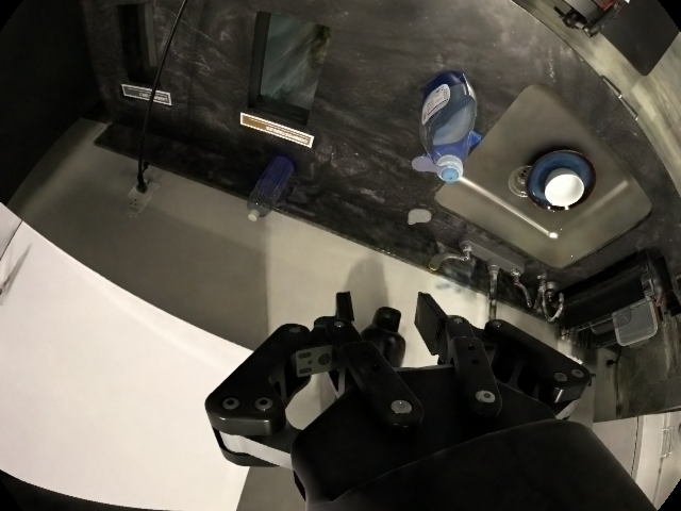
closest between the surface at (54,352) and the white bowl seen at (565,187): The surface at (54,352).
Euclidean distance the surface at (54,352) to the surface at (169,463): 16.1 cm.
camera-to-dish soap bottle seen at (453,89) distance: 32.9 cm.
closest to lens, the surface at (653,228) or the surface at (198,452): The surface at (198,452).
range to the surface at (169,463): 16.5 cm.
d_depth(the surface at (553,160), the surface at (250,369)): 46.9 cm.
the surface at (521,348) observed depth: 9.8 cm.
